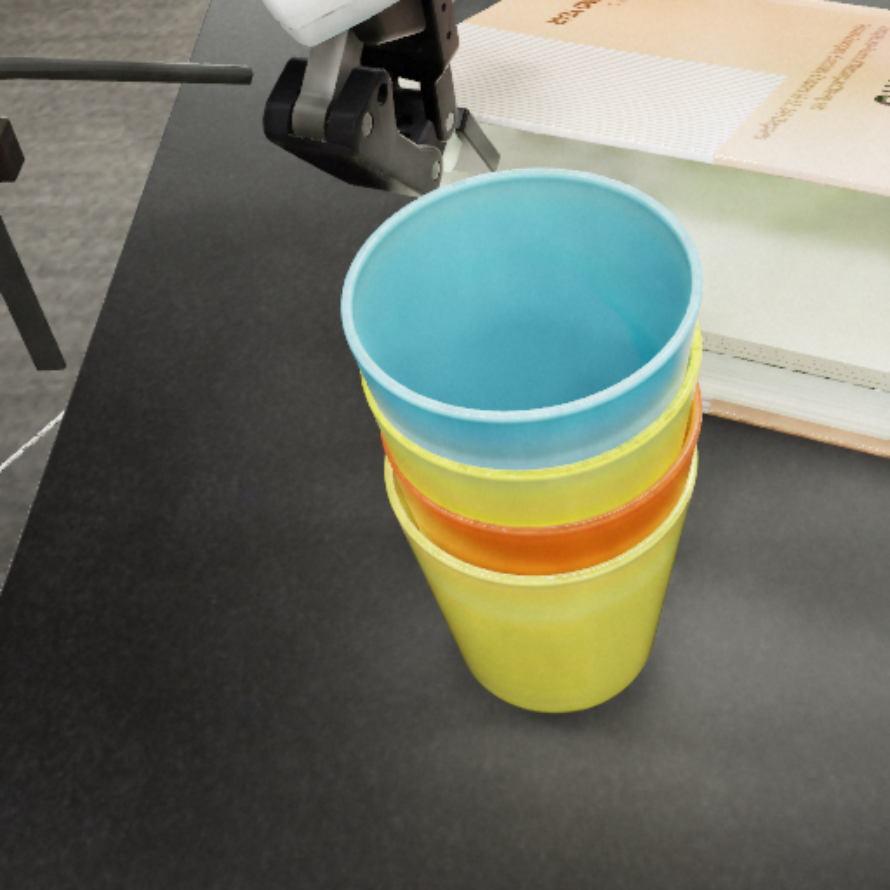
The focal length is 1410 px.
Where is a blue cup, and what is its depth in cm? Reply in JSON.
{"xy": [473, 287], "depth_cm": 34.8}
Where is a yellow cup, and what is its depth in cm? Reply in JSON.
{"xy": [508, 489], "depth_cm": 30.0}
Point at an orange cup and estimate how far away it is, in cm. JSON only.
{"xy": [576, 539], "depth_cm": 31.5}
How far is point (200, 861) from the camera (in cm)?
38.1
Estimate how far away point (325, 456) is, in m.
0.469
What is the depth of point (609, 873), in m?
0.366
